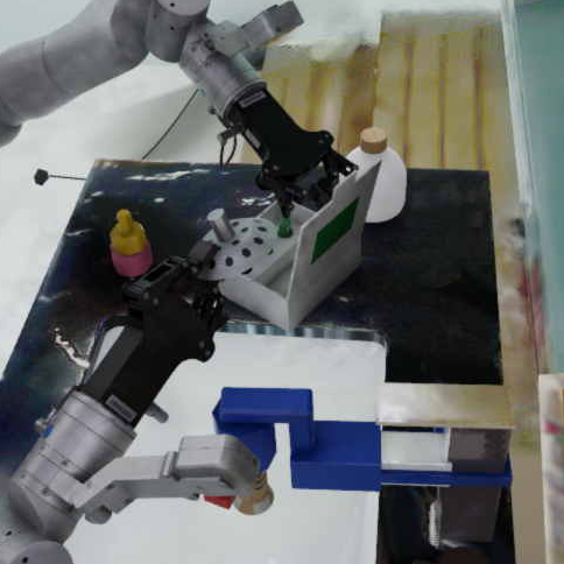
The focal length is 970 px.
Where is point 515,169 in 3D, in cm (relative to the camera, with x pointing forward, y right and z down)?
(226.3, 53.8, -26.2)

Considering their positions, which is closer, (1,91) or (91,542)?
(91,542)

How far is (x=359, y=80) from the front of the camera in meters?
2.717

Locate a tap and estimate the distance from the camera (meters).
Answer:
(464,423), 0.708 meters

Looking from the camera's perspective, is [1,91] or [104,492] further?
[1,91]

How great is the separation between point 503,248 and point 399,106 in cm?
57.3

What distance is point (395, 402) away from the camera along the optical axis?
72.4 cm

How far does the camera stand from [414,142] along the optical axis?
2357 millimetres

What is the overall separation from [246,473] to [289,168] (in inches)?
15.55

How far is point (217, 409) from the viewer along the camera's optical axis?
2.470 feet

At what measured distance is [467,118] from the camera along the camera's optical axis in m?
2.420

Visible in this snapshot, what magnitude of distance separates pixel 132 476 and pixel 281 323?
15.35 inches

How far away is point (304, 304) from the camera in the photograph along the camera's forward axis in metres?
1.010

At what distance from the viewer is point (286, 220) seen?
107.6cm

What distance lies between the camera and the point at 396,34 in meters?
2.735

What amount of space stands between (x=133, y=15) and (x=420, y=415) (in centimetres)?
56.4

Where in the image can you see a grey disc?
(252,245)

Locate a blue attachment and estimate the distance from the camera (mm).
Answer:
(328,462), 755 mm

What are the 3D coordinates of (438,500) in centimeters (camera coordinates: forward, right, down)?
(82.7, 13.0, 18.2)
